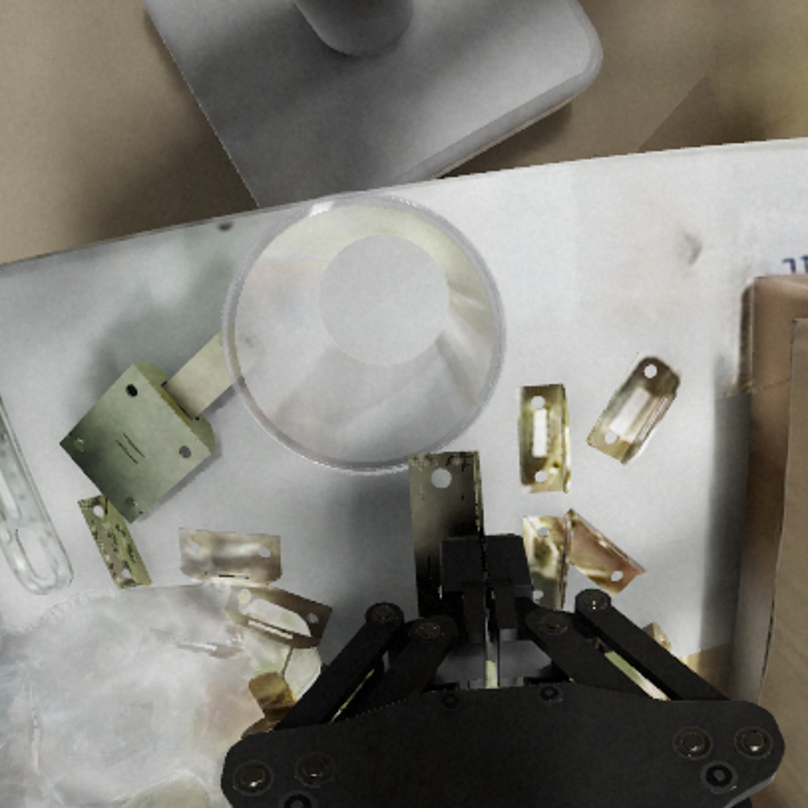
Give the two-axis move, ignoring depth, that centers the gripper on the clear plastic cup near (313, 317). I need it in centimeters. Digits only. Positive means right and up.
(-4.8, +1.7)
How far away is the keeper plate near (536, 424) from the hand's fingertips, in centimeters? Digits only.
9.6
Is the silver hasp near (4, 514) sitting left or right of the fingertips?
left
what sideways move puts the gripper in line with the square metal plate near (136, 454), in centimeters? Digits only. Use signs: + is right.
-11.4
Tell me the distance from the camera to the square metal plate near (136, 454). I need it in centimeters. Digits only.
24.5
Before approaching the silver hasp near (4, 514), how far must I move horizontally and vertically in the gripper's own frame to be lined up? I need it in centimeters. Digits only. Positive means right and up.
(-18.5, -5.9)
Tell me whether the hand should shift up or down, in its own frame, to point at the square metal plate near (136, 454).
down
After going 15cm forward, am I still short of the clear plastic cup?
no
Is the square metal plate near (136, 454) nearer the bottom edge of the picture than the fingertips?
no
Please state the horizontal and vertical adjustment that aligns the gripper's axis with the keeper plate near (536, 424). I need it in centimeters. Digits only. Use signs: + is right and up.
(+2.6, -2.4)
